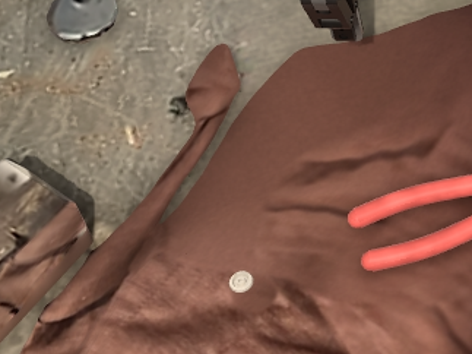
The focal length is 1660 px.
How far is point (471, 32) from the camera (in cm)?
124.6
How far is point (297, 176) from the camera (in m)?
1.18
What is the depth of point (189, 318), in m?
1.11
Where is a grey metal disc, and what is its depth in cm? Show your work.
Location: (67, 15)
Endpoints: (48, 25), (116, 2)
Span in the image = sqrt((116 - 48)**2 + (25 - 2)**2) = 72 px
Real span ~ 5.7 cm
Depth = focal length * real span / span in the image = 1660 * 5.7 / 72 = 131.4 cm
